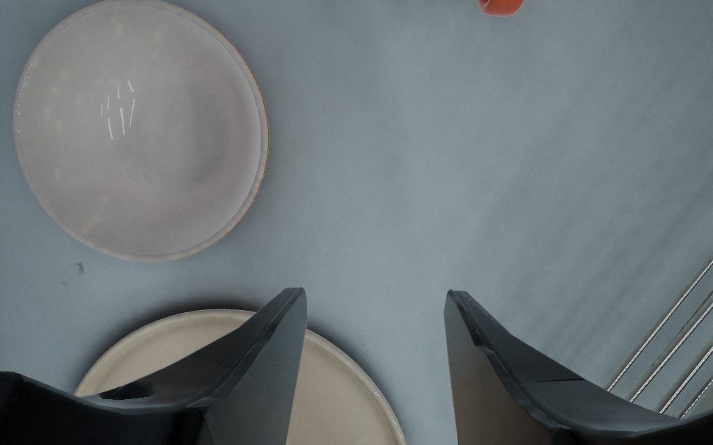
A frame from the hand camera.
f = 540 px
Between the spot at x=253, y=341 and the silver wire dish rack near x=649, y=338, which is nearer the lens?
The spot at x=253, y=341.

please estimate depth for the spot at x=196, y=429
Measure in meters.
0.068 meters.

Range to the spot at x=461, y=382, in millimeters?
125 millimeters.

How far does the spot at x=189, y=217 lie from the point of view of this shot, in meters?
0.284 meters.

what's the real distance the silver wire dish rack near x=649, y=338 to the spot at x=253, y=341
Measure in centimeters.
24.4 centimeters.

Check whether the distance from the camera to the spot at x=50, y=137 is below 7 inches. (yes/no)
No.

